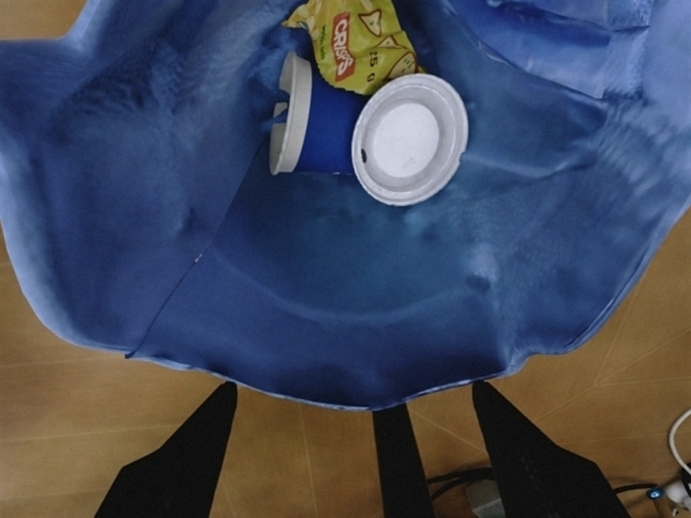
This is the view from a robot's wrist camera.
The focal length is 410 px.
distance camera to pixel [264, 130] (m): 0.344
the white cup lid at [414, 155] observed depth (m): 0.303
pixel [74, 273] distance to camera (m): 0.148
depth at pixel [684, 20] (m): 0.121
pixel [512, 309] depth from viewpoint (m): 0.216
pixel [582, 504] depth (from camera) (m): 0.074
